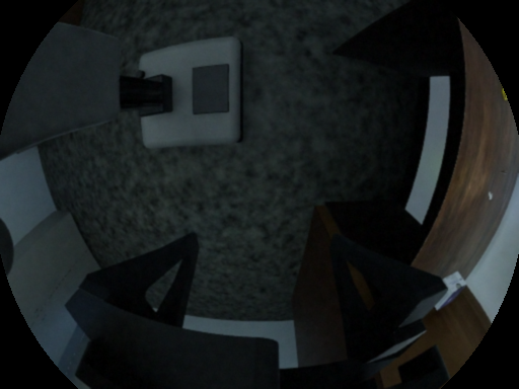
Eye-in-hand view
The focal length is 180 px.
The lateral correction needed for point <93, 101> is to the left.
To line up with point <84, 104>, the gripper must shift left.
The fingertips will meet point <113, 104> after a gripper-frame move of 259 millimeters to the left, 122 millimeters up and 165 millimeters forward.
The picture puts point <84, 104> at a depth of 155 millimeters.
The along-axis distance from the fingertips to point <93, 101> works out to 119 millimeters.
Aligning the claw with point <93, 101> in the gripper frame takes 258 millimeters to the left and 130 millimeters up.
